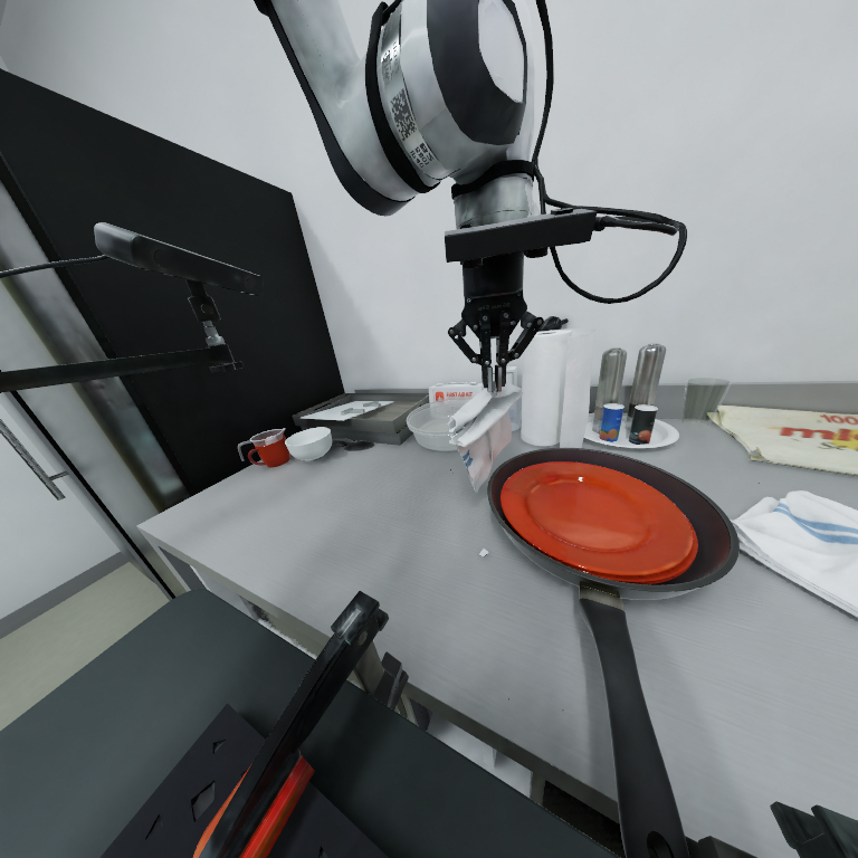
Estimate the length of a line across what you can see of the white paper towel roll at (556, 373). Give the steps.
Real span ≈ 28.3 cm
Endpoints: (550, 445), (560, 329)
Apparent span = √((560 - 550)² + (445 - 329)²) = 116 px
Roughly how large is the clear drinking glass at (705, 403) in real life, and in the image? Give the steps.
Real span ≈ 13.2 cm
Endpoints: (702, 428), (709, 377)
Apparent span = √((709 - 702)² + (428 - 377)²) = 51 px
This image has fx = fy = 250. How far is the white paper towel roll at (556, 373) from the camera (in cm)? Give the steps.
Distance = focal length × real span / apparent span = 250 × 28.3 / 116 = 61.0 cm
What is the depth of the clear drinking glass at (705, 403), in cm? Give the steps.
Distance = focal length × real span / apparent span = 250 × 13.2 / 51 = 64.7 cm
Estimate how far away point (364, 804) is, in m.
0.118
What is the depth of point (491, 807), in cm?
11.3
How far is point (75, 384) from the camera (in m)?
0.538
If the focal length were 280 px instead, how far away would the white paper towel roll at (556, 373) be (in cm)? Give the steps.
Distance = focal length × real span / apparent span = 280 × 28.3 / 116 = 68.3 cm
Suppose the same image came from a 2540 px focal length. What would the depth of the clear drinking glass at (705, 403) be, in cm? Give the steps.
Distance = focal length × real span / apparent span = 2540 × 13.2 / 51 = 657.4 cm
